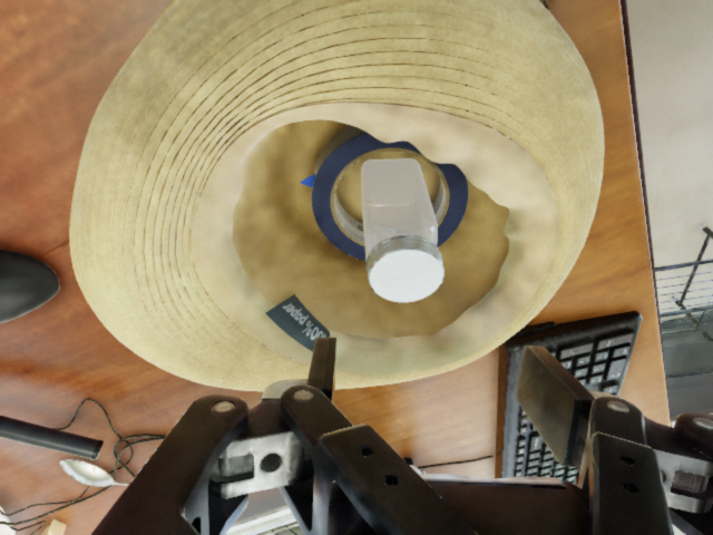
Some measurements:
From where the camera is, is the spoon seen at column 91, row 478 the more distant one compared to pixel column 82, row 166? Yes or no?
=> Yes.
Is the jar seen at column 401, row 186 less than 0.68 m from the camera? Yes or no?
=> Yes.
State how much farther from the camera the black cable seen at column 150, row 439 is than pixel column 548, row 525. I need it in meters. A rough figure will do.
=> 0.44 m.
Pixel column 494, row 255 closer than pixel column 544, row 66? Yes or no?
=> No.
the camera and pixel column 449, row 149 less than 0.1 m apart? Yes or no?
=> No.
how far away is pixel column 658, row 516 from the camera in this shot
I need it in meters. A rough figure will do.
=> 0.08 m.
